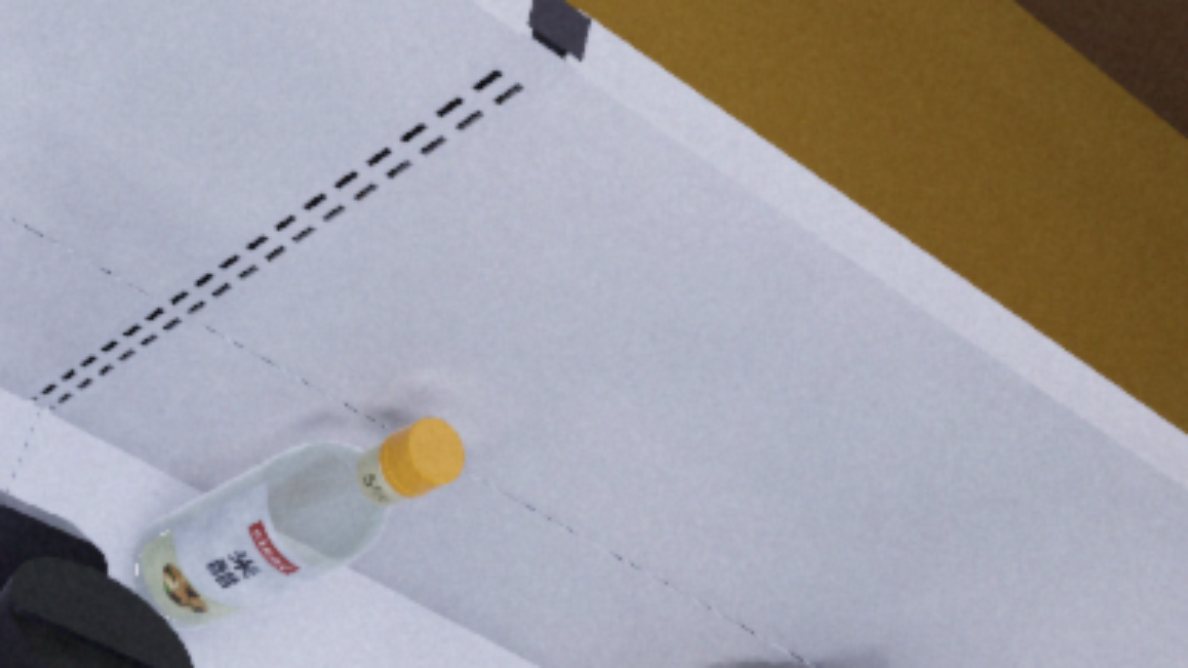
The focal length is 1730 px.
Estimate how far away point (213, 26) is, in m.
0.695
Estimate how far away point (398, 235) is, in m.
0.782
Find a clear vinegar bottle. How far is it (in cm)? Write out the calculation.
Position in the image: (229, 540)
Endpoints: (237, 477), (292, 587)
Apparent size = sqrt((292 - 237)**2 + (587 - 477)**2) = 123 px
Physical size ~ 6.4 cm
Distance = focal length * physical size / apparent size = 1730 * 6.4 / 123 = 90.0 cm
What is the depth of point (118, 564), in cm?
98.7
